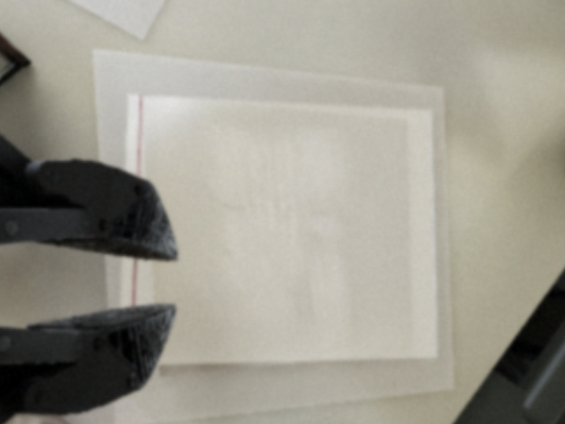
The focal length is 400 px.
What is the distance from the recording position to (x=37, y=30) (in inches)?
9.88

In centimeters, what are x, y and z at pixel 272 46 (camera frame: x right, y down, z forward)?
(0.0, -9.5, 25.1)

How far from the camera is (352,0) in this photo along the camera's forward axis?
258 millimetres

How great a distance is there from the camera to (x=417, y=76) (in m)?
0.249

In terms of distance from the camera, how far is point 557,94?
24.8cm

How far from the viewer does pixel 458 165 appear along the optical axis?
23.8 centimetres

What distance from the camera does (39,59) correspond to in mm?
248

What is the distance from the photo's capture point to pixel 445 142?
0.241m

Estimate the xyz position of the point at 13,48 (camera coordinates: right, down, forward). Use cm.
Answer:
(-13.6, -8.2, 23.5)

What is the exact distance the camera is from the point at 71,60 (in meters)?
0.248

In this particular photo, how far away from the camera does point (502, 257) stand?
22.7cm
